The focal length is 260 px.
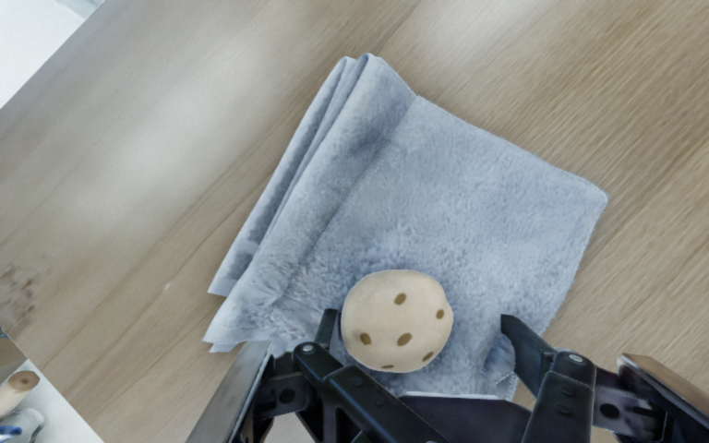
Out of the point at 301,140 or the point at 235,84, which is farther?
the point at 235,84

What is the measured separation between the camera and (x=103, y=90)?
172mm

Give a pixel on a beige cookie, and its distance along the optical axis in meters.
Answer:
(382, 305), 0.111 meters

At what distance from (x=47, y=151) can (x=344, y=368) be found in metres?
0.237

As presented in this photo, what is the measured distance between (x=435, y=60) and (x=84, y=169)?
237 millimetres

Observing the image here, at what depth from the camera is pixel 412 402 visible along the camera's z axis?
0.080 metres

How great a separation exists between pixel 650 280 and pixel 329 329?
187mm

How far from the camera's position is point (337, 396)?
7.7 centimetres

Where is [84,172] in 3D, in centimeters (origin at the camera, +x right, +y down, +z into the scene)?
(-17.6, -3.2, 17.0)

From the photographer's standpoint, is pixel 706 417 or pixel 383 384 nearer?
pixel 706 417

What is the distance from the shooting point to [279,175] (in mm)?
141

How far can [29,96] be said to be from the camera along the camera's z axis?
0.175 meters

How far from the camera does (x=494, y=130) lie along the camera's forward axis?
0.523 ft

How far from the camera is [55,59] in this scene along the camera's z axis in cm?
17.5

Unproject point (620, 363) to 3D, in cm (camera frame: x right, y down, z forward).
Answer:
(9.8, 5.2, 9.6)

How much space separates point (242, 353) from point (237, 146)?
4.92 inches

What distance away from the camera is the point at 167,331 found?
16.3 centimetres

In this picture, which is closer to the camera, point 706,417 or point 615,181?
point 706,417
